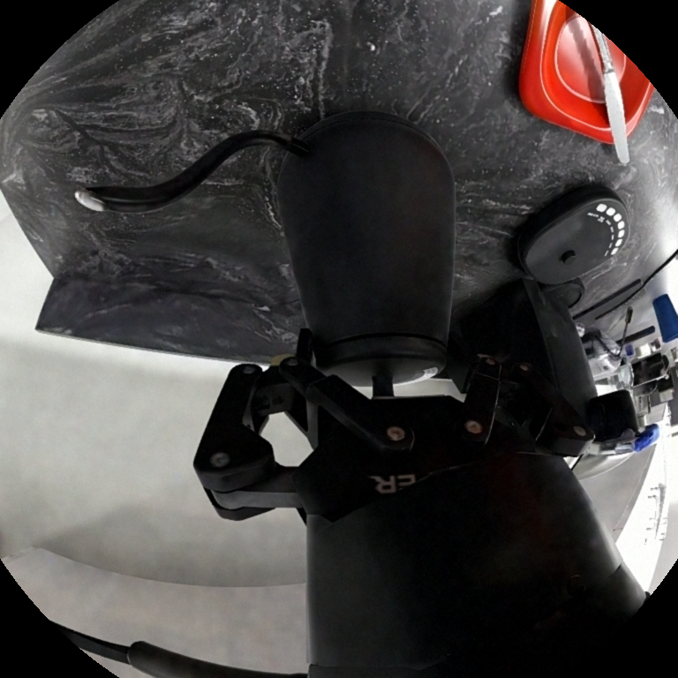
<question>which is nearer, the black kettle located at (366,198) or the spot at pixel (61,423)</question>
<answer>black kettle located at (366,198)</answer>
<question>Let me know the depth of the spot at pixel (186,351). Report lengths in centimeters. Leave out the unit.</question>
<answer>37</answer>
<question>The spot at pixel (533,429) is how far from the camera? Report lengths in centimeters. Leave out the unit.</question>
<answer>10</answer>
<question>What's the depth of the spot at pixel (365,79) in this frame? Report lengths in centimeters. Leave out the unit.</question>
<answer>14</answer>
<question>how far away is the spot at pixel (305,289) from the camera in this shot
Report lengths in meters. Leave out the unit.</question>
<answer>0.15</answer>
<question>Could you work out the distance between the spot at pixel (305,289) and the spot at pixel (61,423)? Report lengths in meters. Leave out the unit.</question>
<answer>0.44</answer>
